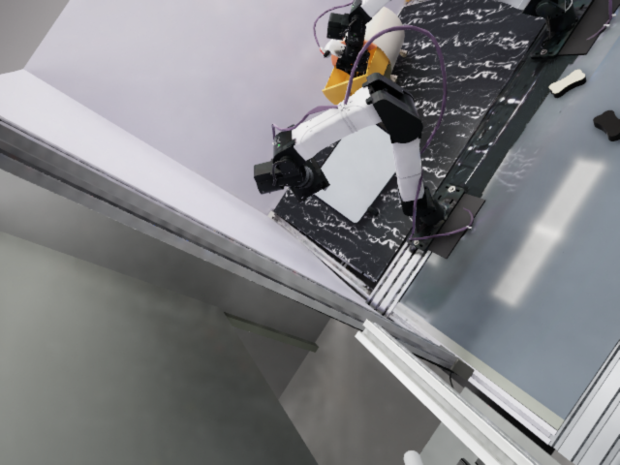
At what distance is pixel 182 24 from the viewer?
3.789 ft

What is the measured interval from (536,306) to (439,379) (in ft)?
1.474

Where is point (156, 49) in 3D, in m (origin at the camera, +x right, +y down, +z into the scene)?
(-0.510, -0.606, 1.140)

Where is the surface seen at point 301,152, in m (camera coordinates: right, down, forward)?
(-0.017, -0.167, 0.716)

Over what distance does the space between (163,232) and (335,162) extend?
0.833 m

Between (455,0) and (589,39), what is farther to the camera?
(455,0)

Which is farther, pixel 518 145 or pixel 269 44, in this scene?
pixel 269 44

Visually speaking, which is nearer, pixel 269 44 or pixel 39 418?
pixel 39 418

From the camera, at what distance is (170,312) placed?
1.277 metres

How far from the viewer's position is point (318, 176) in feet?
2.896

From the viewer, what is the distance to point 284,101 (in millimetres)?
1437

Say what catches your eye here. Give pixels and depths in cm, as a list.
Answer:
- black eraser [612,130]: 73.3 cm
- white-topped eraser [567,83]: 84.8 cm

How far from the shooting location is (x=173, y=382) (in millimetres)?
913

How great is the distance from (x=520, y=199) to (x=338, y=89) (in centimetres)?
76.9

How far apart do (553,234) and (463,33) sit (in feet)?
2.774

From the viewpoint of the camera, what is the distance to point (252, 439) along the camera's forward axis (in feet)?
2.911

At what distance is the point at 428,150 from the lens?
3.551 ft

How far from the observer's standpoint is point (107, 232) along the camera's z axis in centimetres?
125.7
